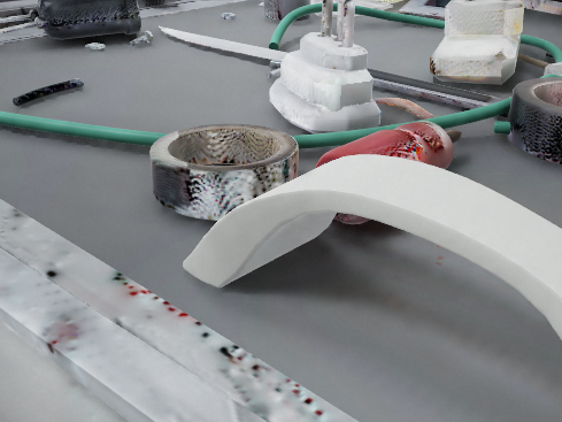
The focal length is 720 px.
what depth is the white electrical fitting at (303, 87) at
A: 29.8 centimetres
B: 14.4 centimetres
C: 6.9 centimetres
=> A: 29.8 centimetres
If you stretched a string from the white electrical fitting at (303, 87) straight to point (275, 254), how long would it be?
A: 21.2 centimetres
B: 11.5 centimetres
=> B: 11.5 centimetres
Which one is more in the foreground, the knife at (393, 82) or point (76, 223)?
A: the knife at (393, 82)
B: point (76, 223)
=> B: point (76, 223)
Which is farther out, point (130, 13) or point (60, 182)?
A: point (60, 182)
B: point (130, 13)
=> B: point (130, 13)
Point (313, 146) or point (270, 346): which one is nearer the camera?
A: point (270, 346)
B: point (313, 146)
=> A: point (270, 346)
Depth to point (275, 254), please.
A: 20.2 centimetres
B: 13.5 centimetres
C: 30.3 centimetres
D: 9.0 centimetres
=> A: 20.2 centimetres
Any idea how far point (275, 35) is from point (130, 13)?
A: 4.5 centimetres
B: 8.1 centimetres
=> B: 8.1 centimetres
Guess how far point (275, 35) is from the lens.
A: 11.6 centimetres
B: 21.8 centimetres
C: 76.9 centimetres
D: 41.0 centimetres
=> D: 41.0 centimetres
